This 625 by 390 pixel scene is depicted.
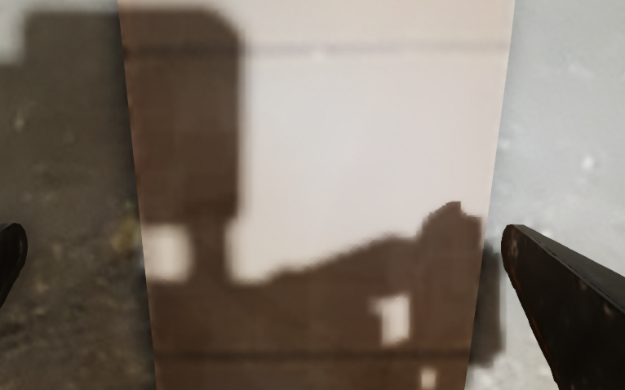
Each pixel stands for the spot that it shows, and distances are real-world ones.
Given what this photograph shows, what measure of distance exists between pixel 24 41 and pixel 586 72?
0.118m

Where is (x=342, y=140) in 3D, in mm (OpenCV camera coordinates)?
(6, -11, 113)

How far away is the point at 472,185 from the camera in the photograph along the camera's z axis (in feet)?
0.378

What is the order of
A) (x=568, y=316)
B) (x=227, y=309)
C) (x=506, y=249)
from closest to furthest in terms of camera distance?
(x=568, y=316)
(x=506, y=249)
(x=227, y=309)

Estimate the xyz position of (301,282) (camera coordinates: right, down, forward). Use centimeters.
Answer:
(-0.2, 1.9, 11.7)

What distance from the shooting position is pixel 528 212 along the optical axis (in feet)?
0.396

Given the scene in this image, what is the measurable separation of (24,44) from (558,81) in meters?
0.113

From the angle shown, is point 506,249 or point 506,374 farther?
point 506,374

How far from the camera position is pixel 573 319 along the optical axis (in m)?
0.074

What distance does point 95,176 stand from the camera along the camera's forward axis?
0.117 metres

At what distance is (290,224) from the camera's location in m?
0.115

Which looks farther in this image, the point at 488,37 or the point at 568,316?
the point at 488,37

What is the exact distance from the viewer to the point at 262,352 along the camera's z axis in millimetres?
118

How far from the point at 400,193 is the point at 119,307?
0.066 meters

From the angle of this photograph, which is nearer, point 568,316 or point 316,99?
point 568,316

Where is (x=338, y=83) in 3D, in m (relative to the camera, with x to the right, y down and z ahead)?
(0.005, -0.023, 0.112)

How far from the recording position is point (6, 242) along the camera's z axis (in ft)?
0.288

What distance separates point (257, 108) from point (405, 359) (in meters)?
0.062

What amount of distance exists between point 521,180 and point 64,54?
0.331ft

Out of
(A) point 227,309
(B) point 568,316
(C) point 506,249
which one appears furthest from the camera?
(A) point 227,309

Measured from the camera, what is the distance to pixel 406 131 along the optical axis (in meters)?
0.113

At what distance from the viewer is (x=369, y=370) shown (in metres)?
0.119

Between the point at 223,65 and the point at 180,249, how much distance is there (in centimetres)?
3.9
